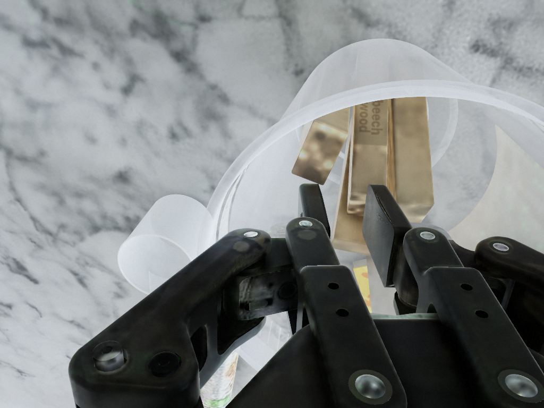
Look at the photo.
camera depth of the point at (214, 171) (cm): 27.5
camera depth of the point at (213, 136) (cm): 26.3
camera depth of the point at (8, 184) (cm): 30.3
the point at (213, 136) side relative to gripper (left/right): left
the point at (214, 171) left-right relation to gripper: left
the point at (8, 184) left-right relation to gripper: left
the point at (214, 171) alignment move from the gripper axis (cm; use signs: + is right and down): (-5.9, 2.7)
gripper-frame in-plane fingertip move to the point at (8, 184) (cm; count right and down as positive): (-20.2, 4.5)
